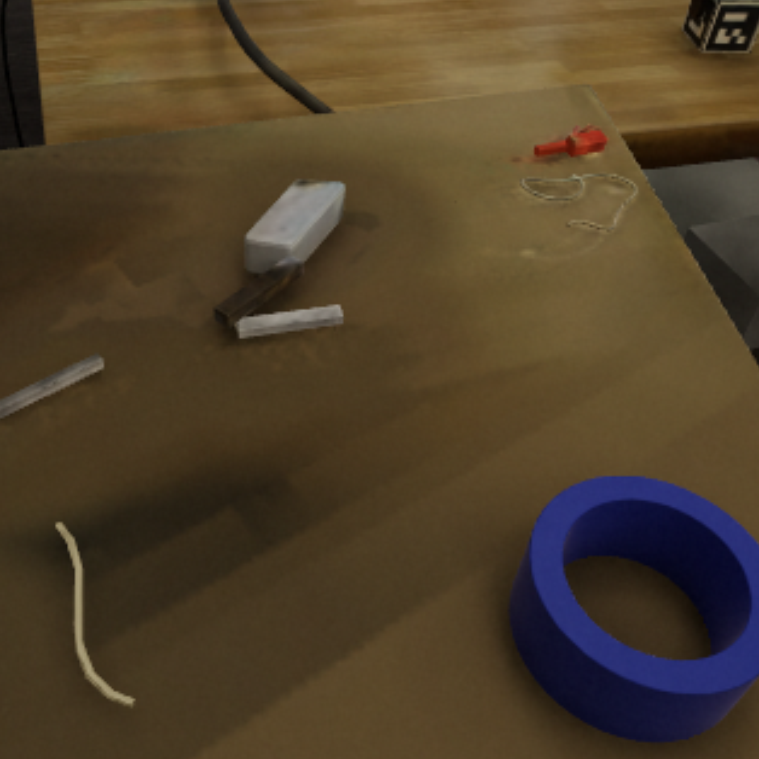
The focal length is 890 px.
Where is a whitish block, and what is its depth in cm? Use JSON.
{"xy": [310, 211], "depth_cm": 56.7}
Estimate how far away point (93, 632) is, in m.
0.392
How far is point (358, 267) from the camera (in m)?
0.578
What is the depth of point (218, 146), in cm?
67.1
